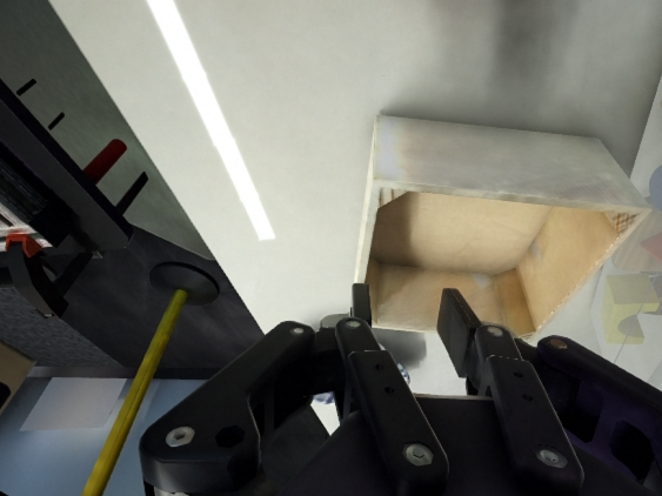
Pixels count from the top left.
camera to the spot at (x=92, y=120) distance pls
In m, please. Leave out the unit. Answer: 1.241
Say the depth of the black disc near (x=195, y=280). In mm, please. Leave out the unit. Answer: 1795
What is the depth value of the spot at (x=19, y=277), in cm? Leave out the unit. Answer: 42.7
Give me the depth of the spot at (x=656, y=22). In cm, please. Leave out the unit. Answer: 16.2
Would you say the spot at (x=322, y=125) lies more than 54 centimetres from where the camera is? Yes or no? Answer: No
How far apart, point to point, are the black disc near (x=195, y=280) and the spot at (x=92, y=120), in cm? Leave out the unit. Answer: 80.9
